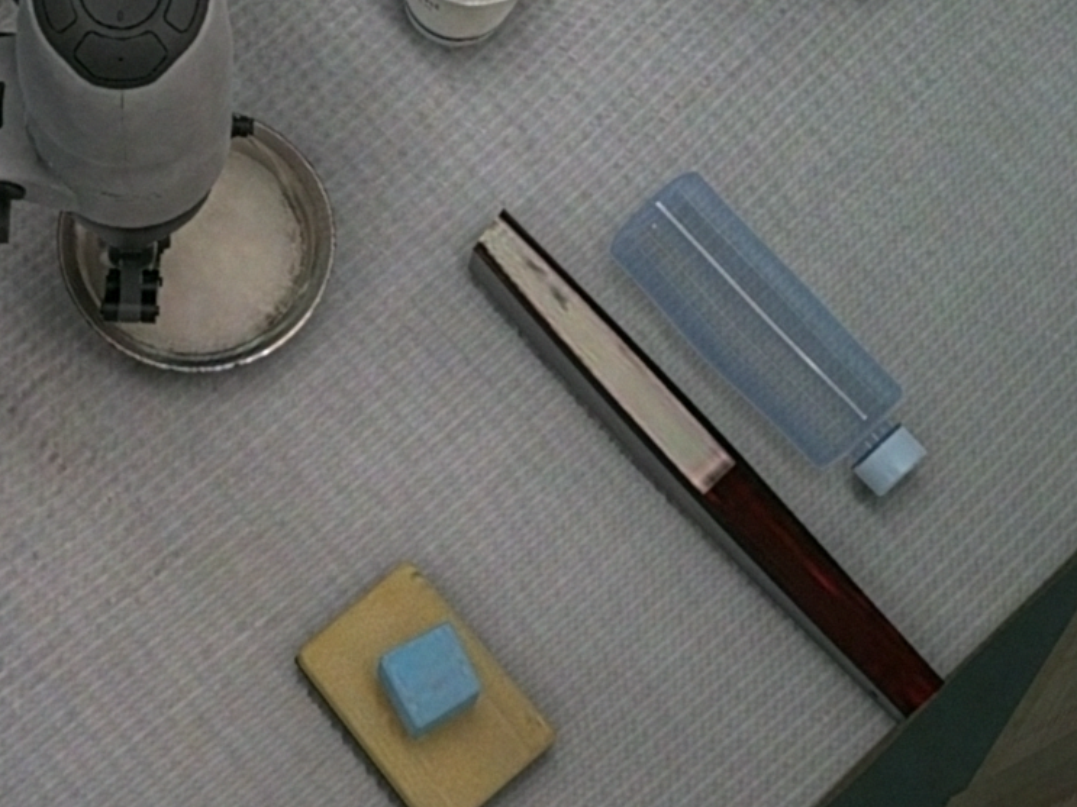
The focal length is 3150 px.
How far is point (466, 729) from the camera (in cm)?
146.8
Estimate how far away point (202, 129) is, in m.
1.279
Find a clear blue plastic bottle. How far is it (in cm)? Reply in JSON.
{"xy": [712, 293], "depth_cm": 151.2}
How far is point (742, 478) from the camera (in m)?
1.509
